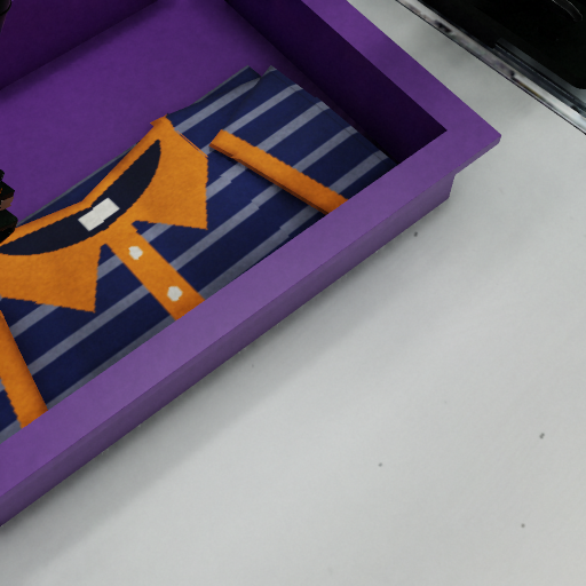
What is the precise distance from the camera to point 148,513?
523 millimetres

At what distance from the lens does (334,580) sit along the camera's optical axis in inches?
19.99

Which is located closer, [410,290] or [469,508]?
[469,508]

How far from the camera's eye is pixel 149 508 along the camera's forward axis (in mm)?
524

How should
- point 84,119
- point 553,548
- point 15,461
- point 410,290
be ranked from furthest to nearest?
point 84,119 > point 410,290 > point 553,548 > point 15,461

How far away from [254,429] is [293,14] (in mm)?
266

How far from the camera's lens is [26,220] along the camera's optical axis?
23.57 inches

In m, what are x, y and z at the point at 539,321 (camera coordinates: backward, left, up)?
(-0.582, -0.145, -0.017)

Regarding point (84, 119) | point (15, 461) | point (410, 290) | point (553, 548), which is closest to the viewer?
point (15, 461)

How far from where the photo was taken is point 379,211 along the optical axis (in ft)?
1.760

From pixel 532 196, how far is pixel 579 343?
0.343 ft

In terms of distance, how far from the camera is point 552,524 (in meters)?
0.524

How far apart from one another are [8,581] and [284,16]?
14.94 inches

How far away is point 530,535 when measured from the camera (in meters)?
0.521

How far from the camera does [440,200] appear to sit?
614 millimetres

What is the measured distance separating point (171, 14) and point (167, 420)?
29.9cm

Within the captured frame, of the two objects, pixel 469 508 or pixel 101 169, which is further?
pixel 101 169

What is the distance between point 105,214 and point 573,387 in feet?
0.958

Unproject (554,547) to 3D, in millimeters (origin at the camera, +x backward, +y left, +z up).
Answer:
(-518, -137, -133)

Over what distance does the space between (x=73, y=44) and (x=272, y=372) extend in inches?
10.80

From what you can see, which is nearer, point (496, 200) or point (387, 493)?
point (387, 493)

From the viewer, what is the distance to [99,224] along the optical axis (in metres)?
0.590

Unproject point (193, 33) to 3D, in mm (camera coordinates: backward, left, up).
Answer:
(-679, 68, 178)
